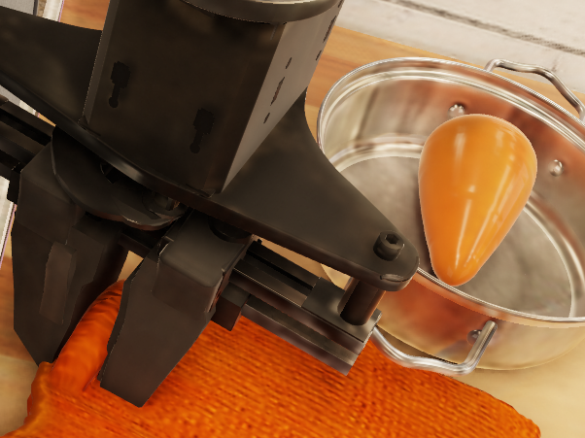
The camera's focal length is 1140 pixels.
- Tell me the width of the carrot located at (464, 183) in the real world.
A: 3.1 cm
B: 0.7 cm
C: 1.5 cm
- A: 3.1 cm
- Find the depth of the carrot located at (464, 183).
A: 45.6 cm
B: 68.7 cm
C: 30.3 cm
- C: 30.3 cm
